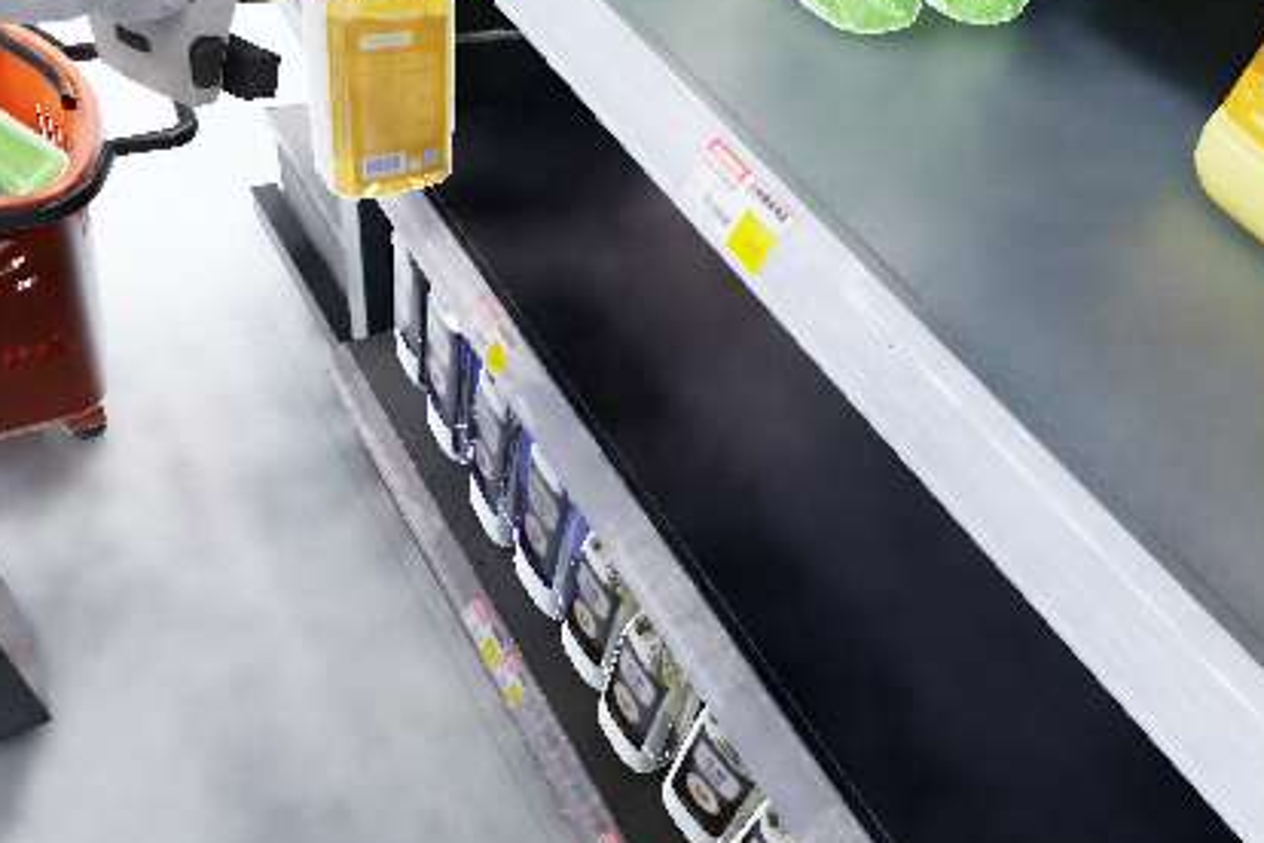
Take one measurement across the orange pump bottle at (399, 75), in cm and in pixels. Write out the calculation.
Real size ≈ 10.1 cm
Edges: (308, 82), (451, 72)
Size in the image = sqrt((451 - 308)^2 + (82 - 72)^2) = 143 px
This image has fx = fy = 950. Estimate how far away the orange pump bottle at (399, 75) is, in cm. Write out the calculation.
Distance from the camera = focal length * real size / size in the image = 950 * 10.1 / 143 = 67.1 cm
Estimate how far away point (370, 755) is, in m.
0.94
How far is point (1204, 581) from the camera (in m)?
0.33
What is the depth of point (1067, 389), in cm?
38.6
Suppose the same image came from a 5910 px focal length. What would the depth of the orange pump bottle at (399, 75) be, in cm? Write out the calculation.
Distance from the camera = focal length * real size / size in the image = 5910 * 10.1 / 143 = 417.4 cm
